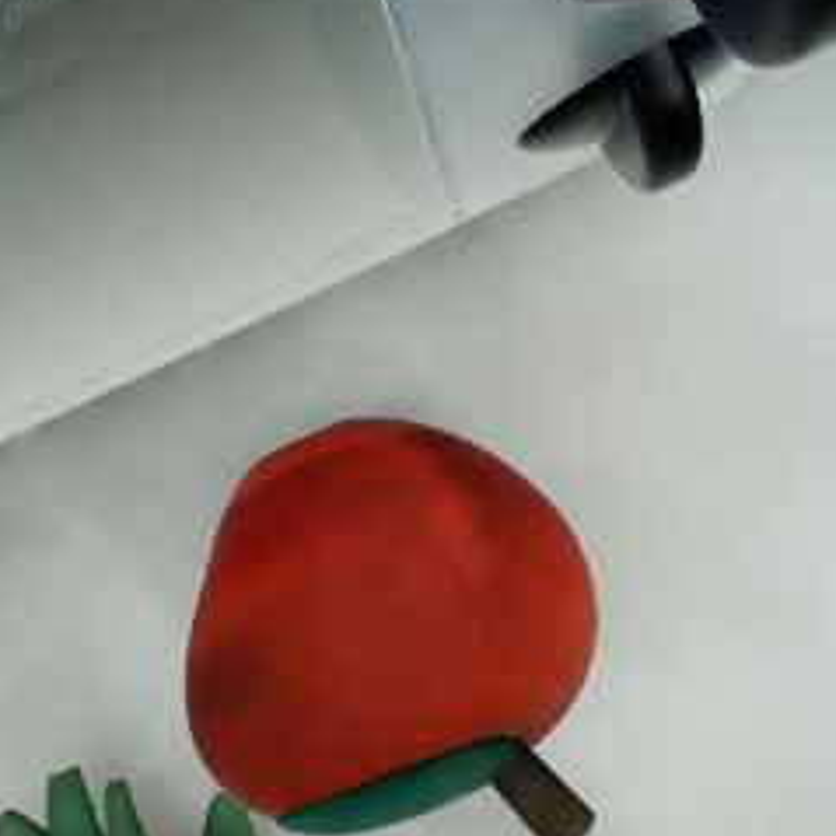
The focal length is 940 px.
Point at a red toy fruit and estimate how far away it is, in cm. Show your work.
Position in the image: (316, 697)
Opposite edges: (382, 828), (416, 423)
Span in pixels = √((416 - 382)² + (828 - 423)²) = 406 px
Actual span ≈ 7.2 cm
Distance = focal length · actual span / span in pixels = 940 · 7.2 / 406 = 16.7 cm
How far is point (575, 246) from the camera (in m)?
0.21
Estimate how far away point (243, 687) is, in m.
0.15
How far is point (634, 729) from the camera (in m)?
0.23
